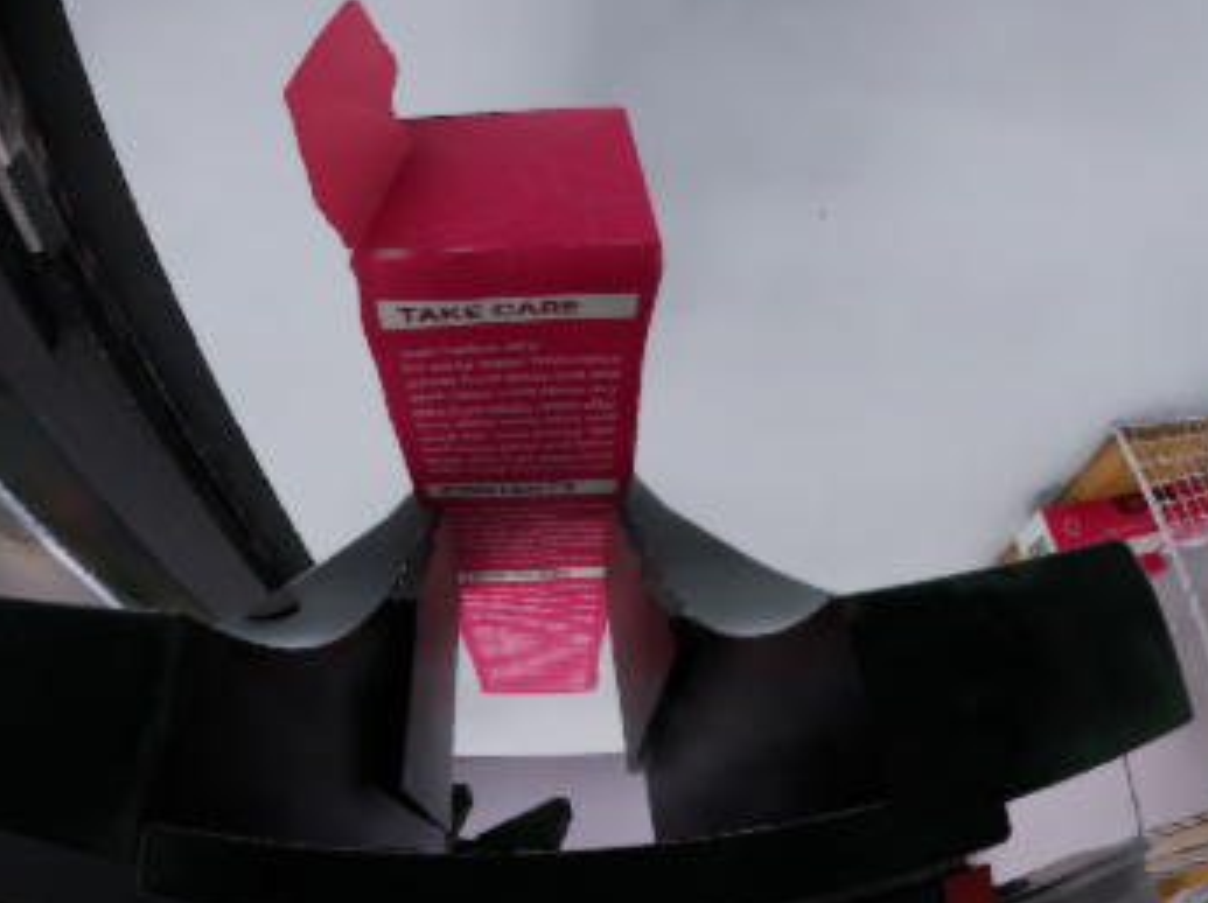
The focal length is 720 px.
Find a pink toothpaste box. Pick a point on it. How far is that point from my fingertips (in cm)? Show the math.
Where the fingertips would meet: pixel (523, 452), depth ≈ 14.1 cm
Pink toothpaste box: pixel (509, 257), depth ≈ 7.5 cm
Forward = object depth − fingertip depth = 7.5 − 14.1 = -6.6 cm
Right of the fingertips ≈ -0.1 cm
Down from the fingertips ≈ -2.9 cm
Straight-line distance = √(forward² + right² + down²) = √((-6.6)² + (-0.1)² + (-2.9)²) = 7.2 cm
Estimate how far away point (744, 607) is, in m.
0.067
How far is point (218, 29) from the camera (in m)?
0.163
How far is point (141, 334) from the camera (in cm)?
26.7
